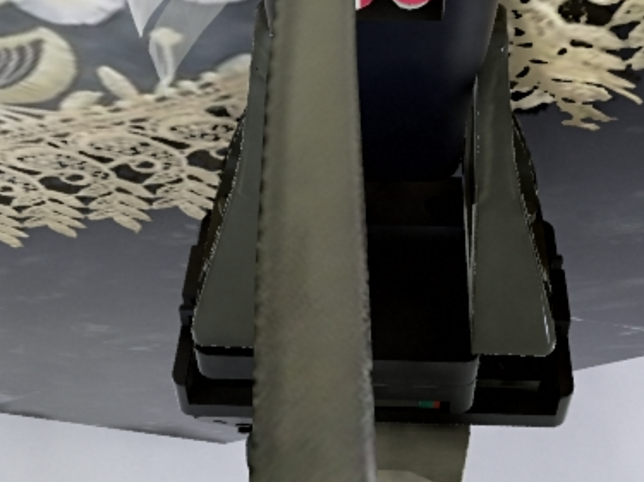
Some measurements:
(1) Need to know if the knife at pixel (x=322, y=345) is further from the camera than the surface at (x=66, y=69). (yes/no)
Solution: no
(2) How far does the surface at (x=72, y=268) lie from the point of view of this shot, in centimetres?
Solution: 41.8 cm
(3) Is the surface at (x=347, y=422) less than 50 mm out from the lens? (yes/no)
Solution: no
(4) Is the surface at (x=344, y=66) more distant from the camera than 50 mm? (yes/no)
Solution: yes
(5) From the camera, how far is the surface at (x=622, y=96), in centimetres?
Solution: 26.4 cm
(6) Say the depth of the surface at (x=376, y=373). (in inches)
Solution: 9.8 in
